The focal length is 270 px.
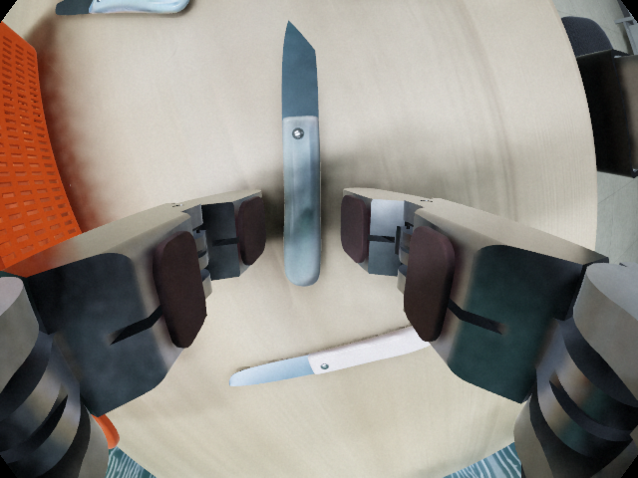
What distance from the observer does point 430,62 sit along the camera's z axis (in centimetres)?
13.3

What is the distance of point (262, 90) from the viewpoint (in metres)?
0.14

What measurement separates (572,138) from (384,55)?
19.3 cm

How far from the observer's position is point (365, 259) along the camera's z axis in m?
0.12

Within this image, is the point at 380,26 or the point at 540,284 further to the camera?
the point at 380,26

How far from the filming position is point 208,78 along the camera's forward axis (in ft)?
0.43

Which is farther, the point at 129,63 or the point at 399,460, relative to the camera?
the point at 399,460

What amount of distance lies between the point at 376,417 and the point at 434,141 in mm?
251

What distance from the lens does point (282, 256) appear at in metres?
0.17

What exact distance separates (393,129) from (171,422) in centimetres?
34.8

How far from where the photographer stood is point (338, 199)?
6.16 inches

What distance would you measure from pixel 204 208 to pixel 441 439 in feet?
1.23

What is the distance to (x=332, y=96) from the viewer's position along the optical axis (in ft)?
0.46

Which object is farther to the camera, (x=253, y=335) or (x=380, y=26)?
(x=253, y=335)

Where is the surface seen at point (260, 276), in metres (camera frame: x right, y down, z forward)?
(-0.038, 0.024, 0.168)

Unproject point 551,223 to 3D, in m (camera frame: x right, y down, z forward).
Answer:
(0.206, -0.014, 0.171)

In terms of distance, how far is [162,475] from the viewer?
0.876 ft
